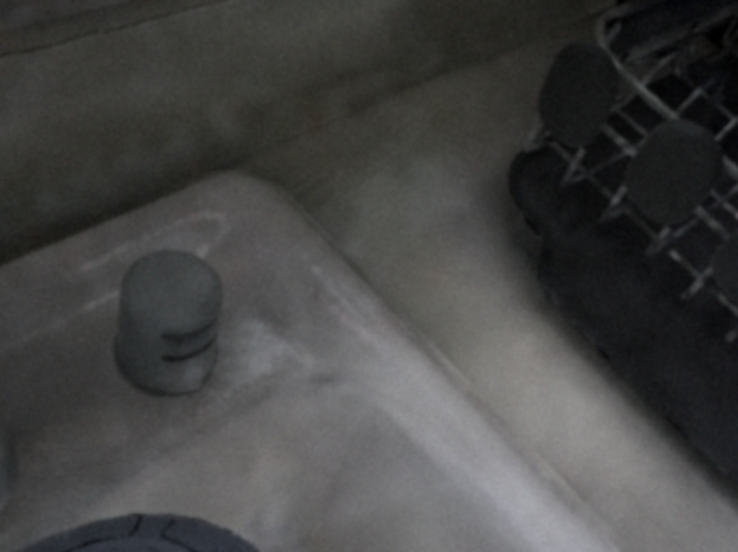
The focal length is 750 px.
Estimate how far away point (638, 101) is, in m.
0.549
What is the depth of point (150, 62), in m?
0.364
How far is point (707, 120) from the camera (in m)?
0.574
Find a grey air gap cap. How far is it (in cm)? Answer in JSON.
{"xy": [169, 312], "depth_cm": 29.3}
